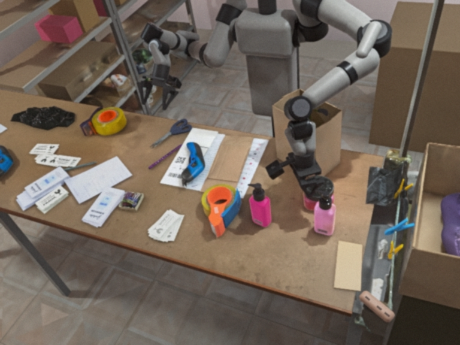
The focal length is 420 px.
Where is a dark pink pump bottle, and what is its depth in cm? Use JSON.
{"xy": [265, 219], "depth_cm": 123.1}
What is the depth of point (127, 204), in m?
1.375
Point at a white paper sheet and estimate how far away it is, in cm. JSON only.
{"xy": [100, 172], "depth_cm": 152.7}
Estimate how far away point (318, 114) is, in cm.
133.6
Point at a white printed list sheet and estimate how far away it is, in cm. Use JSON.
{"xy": [254, 156], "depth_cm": 148.3}
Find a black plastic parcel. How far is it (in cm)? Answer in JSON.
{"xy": [33, 118], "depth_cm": 181.7}
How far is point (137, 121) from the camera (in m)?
1.722
